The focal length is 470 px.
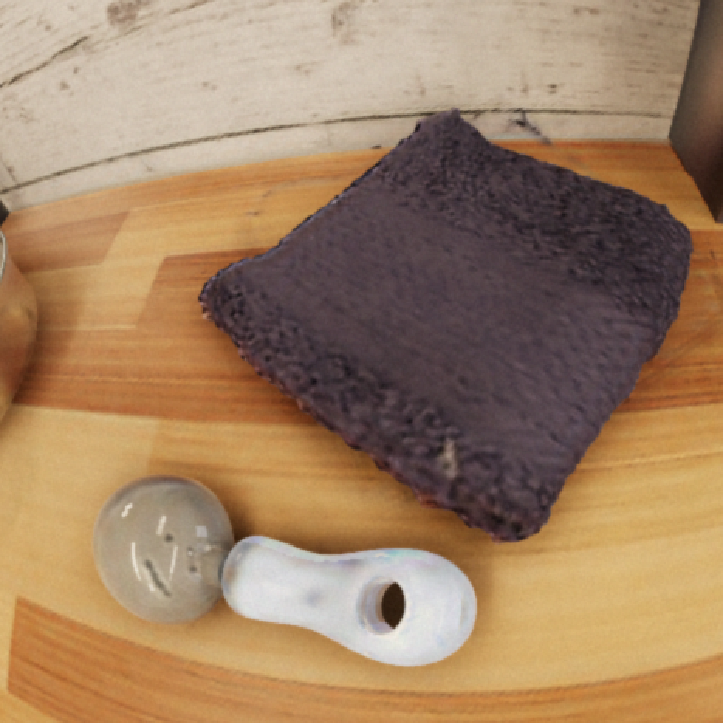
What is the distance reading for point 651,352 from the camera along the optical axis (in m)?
0.10

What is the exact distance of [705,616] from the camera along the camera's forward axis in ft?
0.23

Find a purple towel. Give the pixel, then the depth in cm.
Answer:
[454, 376], 9.9 cm

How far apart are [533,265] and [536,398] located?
36mm

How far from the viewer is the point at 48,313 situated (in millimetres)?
152

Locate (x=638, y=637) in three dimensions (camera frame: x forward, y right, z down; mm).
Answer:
(73, 53, 58)

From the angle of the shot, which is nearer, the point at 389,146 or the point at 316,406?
the point at 316,406

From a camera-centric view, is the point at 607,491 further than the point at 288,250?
No

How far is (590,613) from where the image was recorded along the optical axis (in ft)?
0.26

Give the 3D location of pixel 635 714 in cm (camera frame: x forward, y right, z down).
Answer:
(6.5, 5.1, 7.3)

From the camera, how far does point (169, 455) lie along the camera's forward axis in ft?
0.37

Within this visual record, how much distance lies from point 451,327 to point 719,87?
119 millimetres

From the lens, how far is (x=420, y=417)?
0.10 m

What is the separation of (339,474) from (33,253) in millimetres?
175

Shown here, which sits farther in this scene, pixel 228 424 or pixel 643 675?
pixel 228 424

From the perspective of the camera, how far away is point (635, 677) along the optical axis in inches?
2.71

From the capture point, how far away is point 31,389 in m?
0.14

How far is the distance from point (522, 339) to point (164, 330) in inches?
4.01

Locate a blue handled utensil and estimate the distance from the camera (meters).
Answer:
(167,553), 0.083 meters
